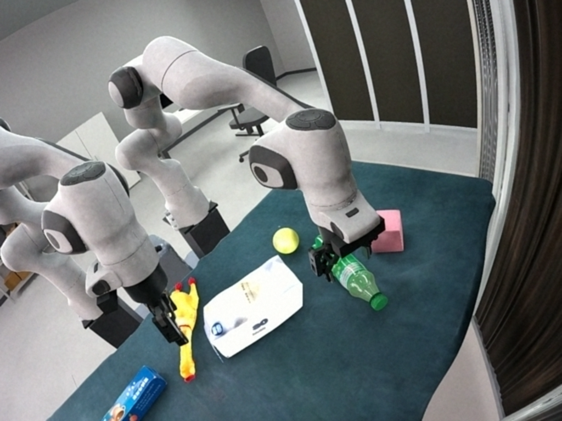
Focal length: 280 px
Determine whether the yellow ball near x=284, y=242 or the white package near x=257, y=311 is closer to the camera.
(A) the white package
(B) the yellow ball
=> A
Estimate the camera's range to the spot at x=321, y=203.
(A) 424 millimeters
(B) 194 millimeters
=> A
Find out if the blue box near x=141, y=387 is farther than 300 millimeters from the camera
(A) Yes
(B) No
=> A
What depth would a depth sensor at the camera report for the spot at x=20, y=141?
(A) 348 millimeters
(B) 505 millimeters
=> A
Depth reading at the spot at x=283, y=136?
(A) 394 millimeters
(B) 764 millimeters
(C) 203 millimeters
(D) 105 millimeters
=> A
So which is further, the spot at x=339, y=139 or the spot at x=130, y=152?
(A) the spot at x=130, y=152
(B) the spot at x=339, y=139
=> A
Nearer to camera: the spot at x=153, y=57, or the spot at x=100, y=303?
(A) the spot at x=153, y=57
(B) the spot at x=100, y=303
=> B
